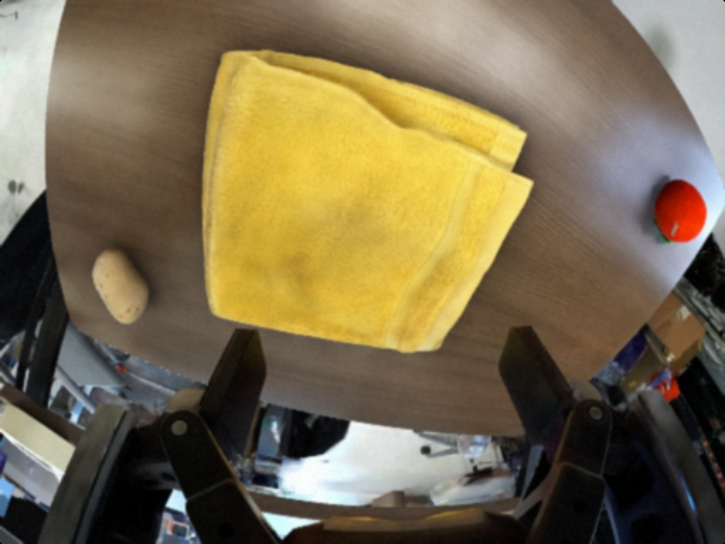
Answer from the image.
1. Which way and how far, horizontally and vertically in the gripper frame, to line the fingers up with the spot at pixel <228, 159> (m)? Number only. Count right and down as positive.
[-0.068, -0.059]
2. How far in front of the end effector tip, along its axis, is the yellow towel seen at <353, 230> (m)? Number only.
0.070
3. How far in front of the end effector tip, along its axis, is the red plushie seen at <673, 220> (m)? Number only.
0.062
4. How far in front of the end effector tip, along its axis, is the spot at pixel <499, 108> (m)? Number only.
0.084
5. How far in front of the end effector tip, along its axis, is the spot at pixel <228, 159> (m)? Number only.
0.042
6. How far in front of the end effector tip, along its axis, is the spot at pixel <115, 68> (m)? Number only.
0.070
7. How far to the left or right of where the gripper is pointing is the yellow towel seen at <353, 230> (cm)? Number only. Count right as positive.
-1.3
